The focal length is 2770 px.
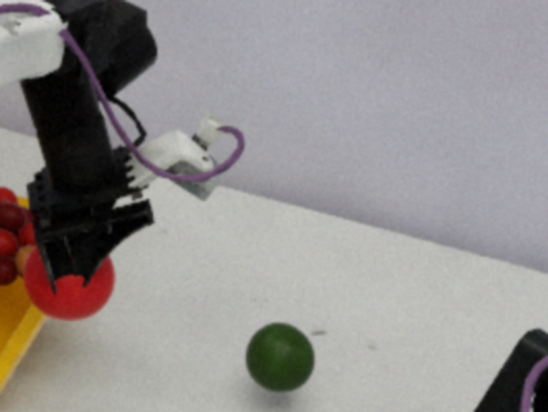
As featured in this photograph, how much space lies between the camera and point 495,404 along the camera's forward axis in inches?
72.11

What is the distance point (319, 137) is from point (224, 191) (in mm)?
114

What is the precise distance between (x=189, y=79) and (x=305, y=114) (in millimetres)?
119

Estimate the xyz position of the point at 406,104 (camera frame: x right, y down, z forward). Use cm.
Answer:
(12.7, -9.7, 266.5)

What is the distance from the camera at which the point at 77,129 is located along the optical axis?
2259 mm

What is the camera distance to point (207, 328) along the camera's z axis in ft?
8.396

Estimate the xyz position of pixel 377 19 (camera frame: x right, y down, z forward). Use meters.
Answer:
(0.098, -0.176, 2.625)

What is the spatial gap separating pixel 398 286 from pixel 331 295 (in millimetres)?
69

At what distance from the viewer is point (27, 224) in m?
2.499

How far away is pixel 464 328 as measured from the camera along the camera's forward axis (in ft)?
8.574

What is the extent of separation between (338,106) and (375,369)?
287 mm

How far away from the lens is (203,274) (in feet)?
8.622

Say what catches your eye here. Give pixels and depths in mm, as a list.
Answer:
- red round fruit (77, 299): 2316 mm
- dark green fruit (274, 361): 2413 mm

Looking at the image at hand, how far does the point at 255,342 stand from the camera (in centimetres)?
242.9

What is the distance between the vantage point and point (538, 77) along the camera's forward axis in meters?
2.612
